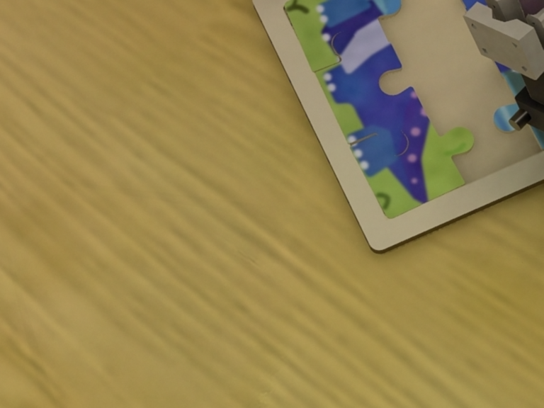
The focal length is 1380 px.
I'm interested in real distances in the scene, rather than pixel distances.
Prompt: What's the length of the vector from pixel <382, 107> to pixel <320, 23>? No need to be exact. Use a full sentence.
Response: A straight line from pixel <382, 107> to pixel <320, 23> would be 4 cm long.

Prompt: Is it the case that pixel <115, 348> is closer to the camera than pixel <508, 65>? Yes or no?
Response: no

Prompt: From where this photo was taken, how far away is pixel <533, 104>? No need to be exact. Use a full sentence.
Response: The range from the camera to pixel <533, 104> is 36 cm.

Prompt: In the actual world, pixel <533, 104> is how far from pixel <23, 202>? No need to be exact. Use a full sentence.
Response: A string stretched from pixel <533, 104> to pixel <23, 202> would measure 19 cm.

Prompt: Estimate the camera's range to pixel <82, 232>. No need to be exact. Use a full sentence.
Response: The camera sees pixel <82, 232> at a depth of 46 cm.

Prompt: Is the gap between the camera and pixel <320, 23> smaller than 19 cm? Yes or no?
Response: no

